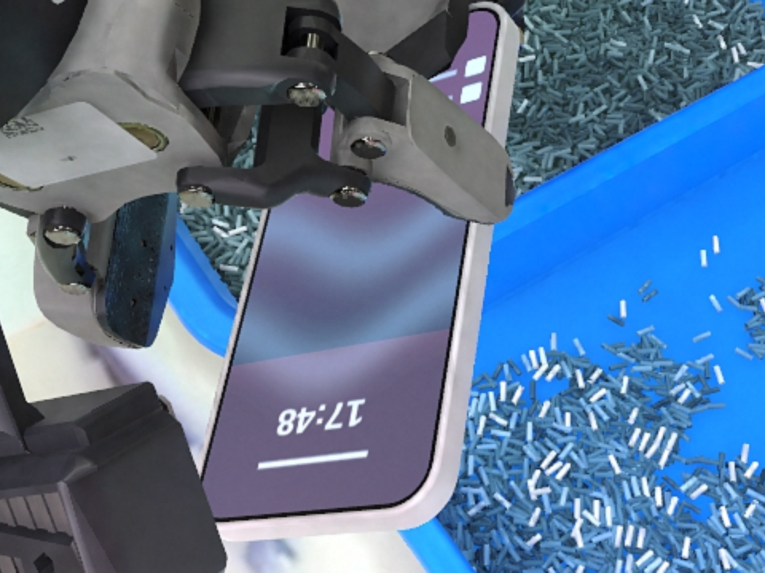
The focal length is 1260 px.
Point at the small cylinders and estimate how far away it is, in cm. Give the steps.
Pixel: (568, 492)
Opposite edges: (516, 505), (626, 483)
Size in pixels = √((626 - 516)² + (505 - 483)²) = 112 px
Physical size ≈ 4.9 cm
Depth = focal length · physical size / size in pixels = 1260 · 4.9 / 112 = 55.1 cm
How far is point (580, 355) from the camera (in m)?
0.58
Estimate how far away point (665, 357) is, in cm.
58.2
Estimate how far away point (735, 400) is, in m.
0.57
